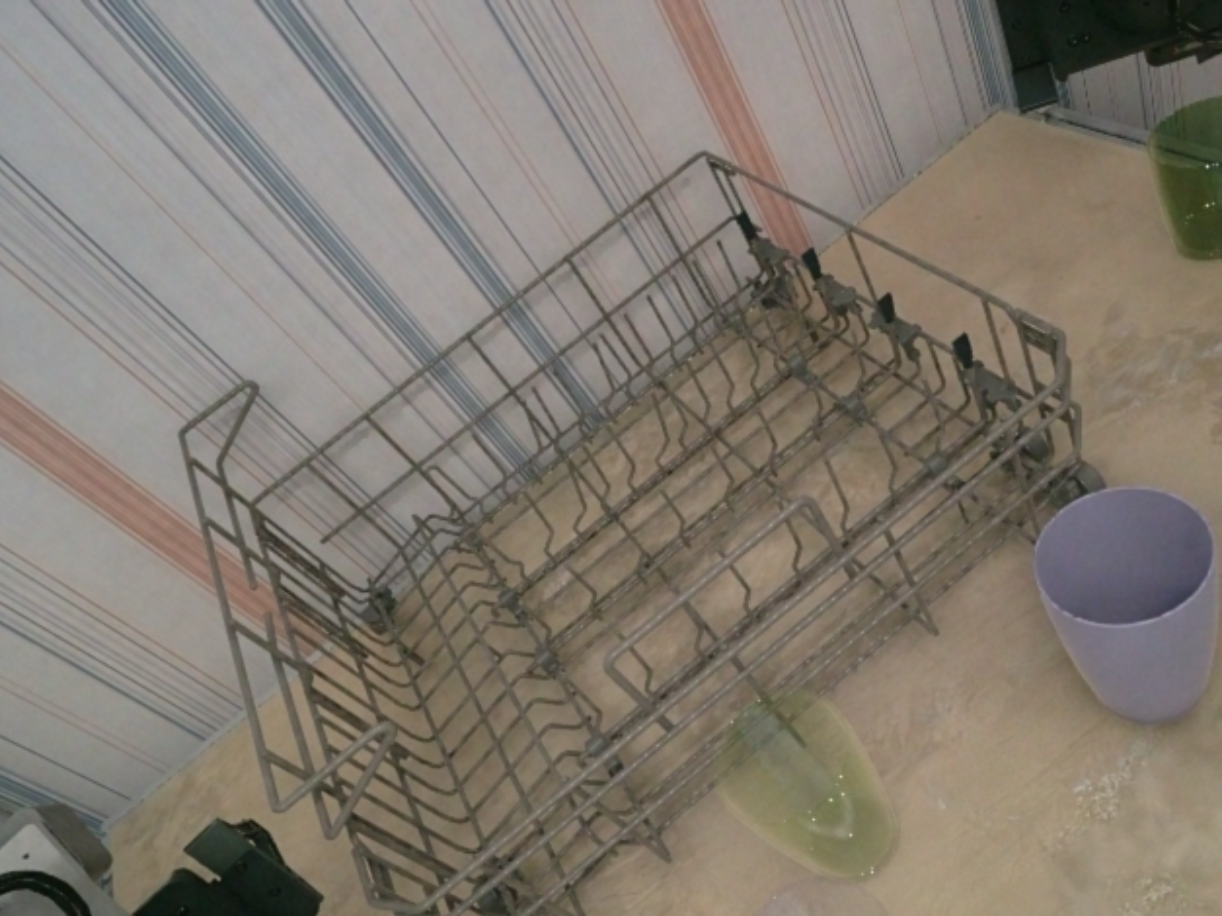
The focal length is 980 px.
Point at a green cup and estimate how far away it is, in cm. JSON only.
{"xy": [780, 784], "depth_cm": 58.4}
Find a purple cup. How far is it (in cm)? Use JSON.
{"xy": [1113, 552], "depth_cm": 54.9}
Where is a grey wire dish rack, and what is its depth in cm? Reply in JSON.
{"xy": [1080, 482], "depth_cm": 63.9}
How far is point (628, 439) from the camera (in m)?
0.93
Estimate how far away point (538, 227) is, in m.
0.86
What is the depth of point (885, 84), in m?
0.95
